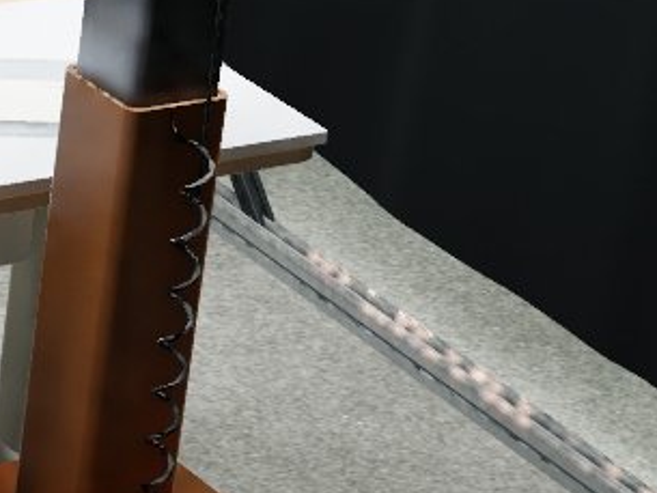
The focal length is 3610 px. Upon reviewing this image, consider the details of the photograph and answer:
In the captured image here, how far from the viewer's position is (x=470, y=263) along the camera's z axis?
5543 millimetres

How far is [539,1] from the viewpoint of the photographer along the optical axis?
5.330m

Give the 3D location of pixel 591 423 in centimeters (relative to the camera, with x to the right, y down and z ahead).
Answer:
(39.7, 26.7, 545.9)

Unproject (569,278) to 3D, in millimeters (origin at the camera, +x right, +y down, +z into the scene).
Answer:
(358, 48, 5371)

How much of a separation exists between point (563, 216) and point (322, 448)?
505 millimetres

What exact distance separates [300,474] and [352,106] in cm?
78.2

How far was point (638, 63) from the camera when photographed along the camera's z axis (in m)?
5.176

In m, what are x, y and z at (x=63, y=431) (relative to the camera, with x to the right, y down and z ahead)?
(-0.304, 0.213, 4.132)

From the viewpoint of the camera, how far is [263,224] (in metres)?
5.839

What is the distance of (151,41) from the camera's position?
154.20 inches

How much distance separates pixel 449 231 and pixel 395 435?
0.398 metres

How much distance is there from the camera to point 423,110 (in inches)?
219.37

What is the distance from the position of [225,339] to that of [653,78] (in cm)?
83.0

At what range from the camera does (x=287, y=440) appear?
5.265m

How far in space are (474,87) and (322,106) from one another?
1.277ft

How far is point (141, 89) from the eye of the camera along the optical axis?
12.916 ft

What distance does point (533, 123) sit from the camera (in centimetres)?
538.6
